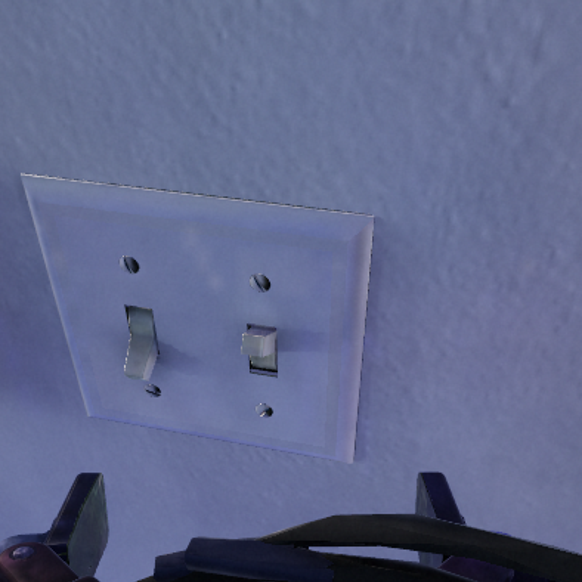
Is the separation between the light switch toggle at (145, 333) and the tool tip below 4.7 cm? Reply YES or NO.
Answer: NO
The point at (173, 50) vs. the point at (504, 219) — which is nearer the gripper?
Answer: point at (504, 219)
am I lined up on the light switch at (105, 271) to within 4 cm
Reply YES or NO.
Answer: NO
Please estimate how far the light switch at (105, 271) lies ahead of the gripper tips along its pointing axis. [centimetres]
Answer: 5.6
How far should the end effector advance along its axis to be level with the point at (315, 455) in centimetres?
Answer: 7.0
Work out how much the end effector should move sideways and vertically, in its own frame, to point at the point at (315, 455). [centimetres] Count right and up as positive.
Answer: (1.9, -2.6)
